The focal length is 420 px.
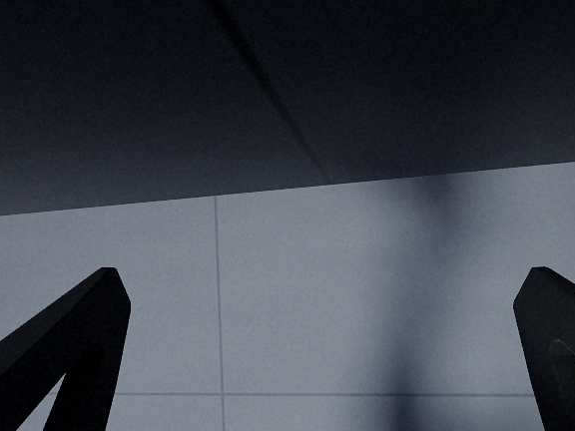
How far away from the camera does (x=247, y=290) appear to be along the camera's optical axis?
0.767 meters

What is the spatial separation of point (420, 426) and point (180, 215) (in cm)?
56.3

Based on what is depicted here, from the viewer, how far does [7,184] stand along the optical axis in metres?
0.563

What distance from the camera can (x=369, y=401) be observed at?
70.1 centimetres

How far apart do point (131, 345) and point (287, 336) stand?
12.03 inches

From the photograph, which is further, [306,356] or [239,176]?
[306,356]

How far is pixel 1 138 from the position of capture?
395 millimetres

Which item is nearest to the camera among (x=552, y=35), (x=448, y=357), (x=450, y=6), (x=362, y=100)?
(x=450, y=6)

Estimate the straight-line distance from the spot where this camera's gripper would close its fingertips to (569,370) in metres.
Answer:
0.052

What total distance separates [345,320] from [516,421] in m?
0.306

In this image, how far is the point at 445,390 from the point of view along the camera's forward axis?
675 millimetres

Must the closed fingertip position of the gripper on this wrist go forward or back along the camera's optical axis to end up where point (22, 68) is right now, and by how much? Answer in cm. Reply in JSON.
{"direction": "forward", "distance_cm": 18.0}

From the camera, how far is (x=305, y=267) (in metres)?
0.746

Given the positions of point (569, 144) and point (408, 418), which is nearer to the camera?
point (569, 144)

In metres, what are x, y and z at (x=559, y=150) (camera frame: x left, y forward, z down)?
(-0.345, 0.520, -0.083)

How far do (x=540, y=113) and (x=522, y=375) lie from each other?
1.506ft

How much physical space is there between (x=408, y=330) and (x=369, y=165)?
31.3 centimetres

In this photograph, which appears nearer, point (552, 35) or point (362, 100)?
point (552, 35)

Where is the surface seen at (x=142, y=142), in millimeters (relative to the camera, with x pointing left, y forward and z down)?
(144, 421, -73)

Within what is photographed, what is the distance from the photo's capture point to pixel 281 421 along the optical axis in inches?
28.81

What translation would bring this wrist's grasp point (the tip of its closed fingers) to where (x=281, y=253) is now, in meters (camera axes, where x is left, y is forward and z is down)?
(0.019, 0.664, 0.054)

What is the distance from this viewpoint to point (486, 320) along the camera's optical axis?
2.200 feet

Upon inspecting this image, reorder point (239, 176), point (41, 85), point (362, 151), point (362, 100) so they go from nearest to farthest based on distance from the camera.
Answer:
point (41, 85), point (362, 100), point (362, 151), point (239, 176)

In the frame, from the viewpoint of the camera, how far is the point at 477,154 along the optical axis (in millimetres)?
521

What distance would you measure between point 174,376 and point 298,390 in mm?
236

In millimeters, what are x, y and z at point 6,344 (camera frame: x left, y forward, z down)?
(43, 65, 20)

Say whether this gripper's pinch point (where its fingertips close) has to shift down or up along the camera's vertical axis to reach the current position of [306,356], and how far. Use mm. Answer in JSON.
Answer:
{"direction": "down", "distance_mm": 231}
